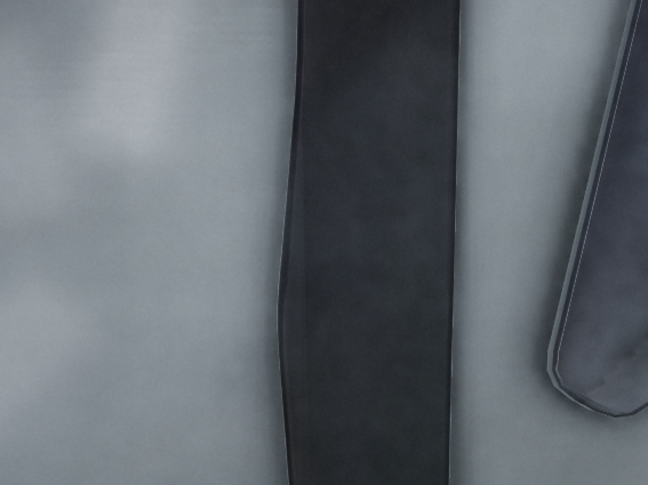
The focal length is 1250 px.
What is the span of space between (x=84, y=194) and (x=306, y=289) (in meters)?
0.023

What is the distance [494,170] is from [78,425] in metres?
0.045

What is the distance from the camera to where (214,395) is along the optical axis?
11.4cm

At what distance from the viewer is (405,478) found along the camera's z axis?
109 mm

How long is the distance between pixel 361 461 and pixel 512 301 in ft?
0.067

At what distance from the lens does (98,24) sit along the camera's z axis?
0.117 meters

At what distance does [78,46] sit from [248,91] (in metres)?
0.017

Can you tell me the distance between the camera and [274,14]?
0.117m

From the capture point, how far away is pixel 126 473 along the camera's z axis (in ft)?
0.374

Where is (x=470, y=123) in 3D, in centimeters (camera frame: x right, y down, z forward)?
(1.3, -1.1, 11.6)

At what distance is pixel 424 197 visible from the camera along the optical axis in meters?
0.111

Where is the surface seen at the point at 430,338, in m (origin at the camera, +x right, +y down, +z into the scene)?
(0.009, 0.008, 0.110)

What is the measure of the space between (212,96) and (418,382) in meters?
0.033

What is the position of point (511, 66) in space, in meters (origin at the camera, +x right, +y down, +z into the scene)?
(0.017, -0.016, 0.116)

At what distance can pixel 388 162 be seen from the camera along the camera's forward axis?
11.1 cm

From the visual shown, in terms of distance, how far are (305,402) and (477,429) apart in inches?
0.65

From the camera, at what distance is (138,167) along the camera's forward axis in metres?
0.116

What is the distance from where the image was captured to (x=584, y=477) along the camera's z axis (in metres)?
0.114
